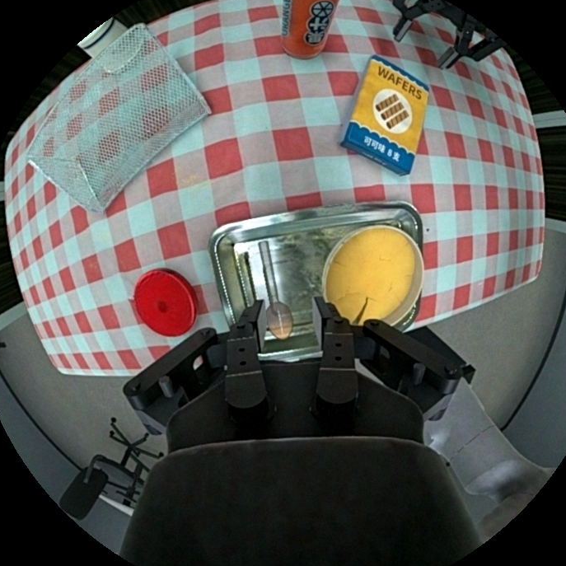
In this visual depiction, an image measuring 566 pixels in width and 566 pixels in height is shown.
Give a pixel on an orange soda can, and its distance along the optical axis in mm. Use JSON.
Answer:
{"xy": [303, 44], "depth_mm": 145}

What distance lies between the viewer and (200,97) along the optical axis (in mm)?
164

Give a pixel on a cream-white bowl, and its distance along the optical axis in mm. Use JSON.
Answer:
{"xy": [417, 289], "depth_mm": 219}

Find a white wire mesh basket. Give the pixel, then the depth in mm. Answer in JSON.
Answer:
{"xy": [205, 104], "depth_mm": 178}

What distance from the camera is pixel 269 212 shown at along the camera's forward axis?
0.24 meters

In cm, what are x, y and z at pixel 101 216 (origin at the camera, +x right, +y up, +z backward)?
(-25.8, 9.4, -23.2)

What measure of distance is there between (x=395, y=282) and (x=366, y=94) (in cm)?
22.0

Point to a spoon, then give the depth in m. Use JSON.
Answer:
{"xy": [274, 311], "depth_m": 0.279}

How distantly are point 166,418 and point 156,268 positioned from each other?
0.24 meters

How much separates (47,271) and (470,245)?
742 millimetres

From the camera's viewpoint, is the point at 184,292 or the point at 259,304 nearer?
the point at 259,304

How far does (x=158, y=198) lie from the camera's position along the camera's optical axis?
23.2 cm

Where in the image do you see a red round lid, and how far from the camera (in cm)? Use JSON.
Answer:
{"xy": [174, 311], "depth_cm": 26.4}

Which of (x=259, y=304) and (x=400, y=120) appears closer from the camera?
(x=259, y=304)

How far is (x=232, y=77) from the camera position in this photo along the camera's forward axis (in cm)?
18.6

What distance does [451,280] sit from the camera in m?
0.28

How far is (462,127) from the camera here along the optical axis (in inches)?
7.86

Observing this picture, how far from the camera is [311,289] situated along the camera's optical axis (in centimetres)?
27.3

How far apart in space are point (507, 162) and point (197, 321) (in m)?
0.59

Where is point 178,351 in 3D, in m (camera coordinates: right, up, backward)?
(-0.048, -0.031, -0.092)

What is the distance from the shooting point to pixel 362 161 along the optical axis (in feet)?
0.74

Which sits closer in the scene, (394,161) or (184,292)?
(394,161)
